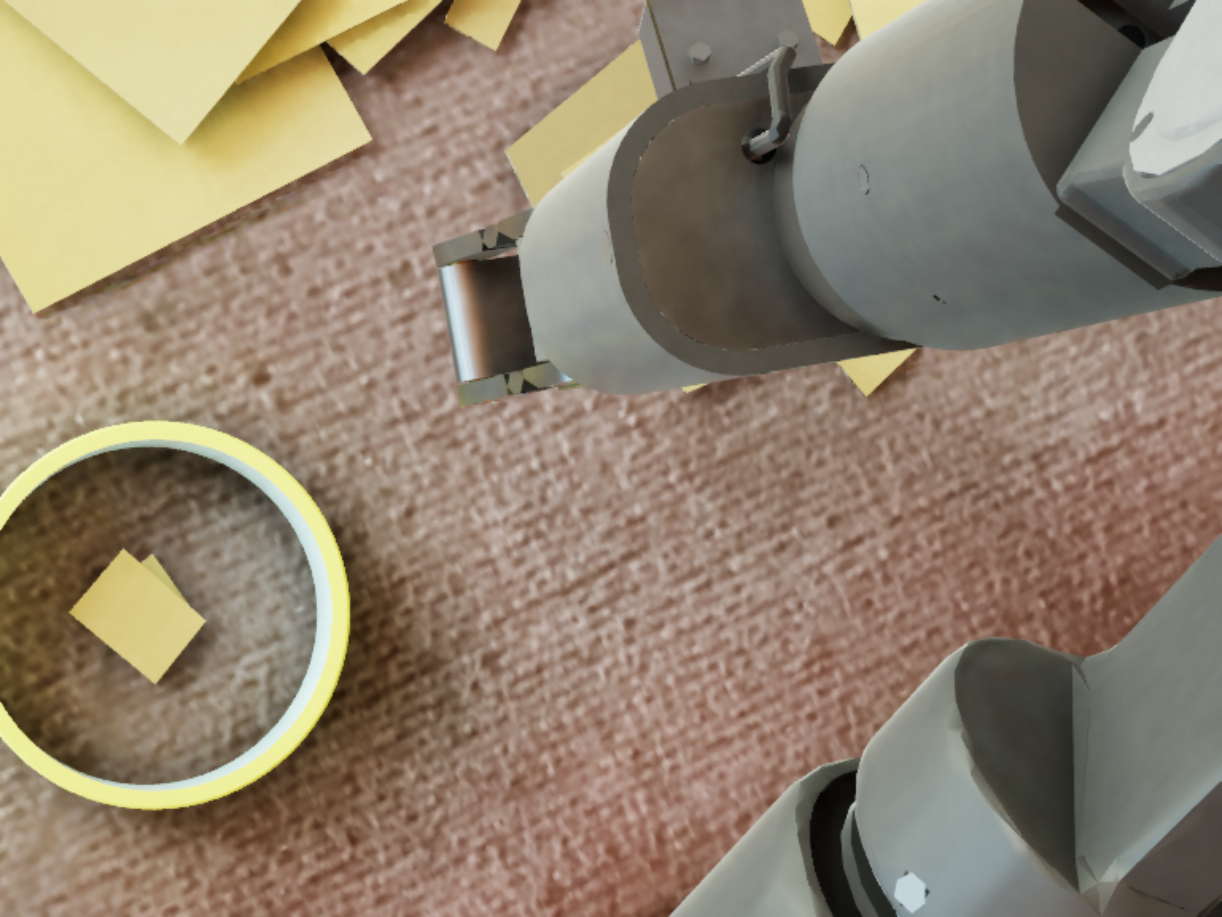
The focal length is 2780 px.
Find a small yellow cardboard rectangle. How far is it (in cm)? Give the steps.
Location: (129, 629)
Edges: (96, 581), (181, 651)
Span in the image = √((181 − 96)² + (651 − 581)²) = 110 px
True span ≈ 2.4 cm
Distance from the camera = focal length × true span ÷ span in the image = 2780 × 2.4 ÷ 110 = 60.7 cm
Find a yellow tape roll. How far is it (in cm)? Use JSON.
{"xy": [320, 683], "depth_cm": 60.8}
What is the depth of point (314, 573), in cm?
63.1
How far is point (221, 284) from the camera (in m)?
0.633
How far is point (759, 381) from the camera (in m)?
0.662
